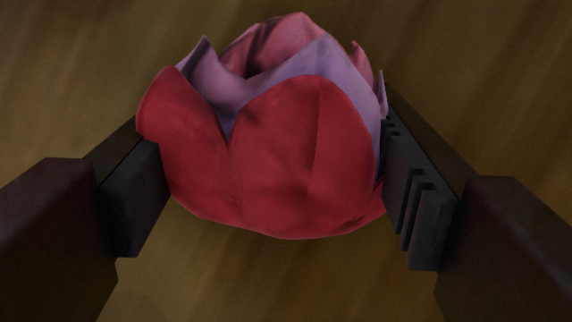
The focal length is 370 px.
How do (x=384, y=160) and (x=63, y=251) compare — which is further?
(x=384, y=160)

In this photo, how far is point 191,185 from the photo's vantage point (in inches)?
2.41

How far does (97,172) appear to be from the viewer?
0.049 meters

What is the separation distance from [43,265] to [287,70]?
44mm

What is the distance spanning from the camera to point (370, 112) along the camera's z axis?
6.9 cm

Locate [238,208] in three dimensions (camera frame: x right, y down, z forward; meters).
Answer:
(-0.008, 0.008, 0.064)

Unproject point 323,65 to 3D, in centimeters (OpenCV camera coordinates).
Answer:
(0.7, -1.6, 6.5)

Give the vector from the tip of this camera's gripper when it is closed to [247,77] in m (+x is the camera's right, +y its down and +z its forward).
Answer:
(-0.007, 0.000, -0.030)

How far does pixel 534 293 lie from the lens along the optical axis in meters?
0.032

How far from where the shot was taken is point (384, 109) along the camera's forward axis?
0.073 metres

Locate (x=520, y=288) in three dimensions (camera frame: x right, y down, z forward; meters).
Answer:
(0.021, 0.012, 0.034)

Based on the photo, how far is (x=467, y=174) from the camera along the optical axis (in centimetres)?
5.3

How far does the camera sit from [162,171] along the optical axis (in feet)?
0.201

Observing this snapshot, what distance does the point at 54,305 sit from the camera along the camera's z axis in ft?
0.126

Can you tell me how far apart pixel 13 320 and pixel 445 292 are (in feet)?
0.158

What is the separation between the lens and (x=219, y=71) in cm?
6.3

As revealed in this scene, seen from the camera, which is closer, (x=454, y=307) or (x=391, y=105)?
(x=454, y=307)

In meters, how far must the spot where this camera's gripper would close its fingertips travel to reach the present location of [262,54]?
0.030

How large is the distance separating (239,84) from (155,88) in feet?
0.045

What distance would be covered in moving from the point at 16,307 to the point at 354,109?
0.049m

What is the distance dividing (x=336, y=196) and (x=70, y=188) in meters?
0.038

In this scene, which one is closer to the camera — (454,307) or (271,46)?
(454,307)

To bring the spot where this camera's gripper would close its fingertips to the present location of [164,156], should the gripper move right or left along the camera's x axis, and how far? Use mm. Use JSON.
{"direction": "left", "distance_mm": 19}

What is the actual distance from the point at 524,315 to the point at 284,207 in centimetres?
3.5
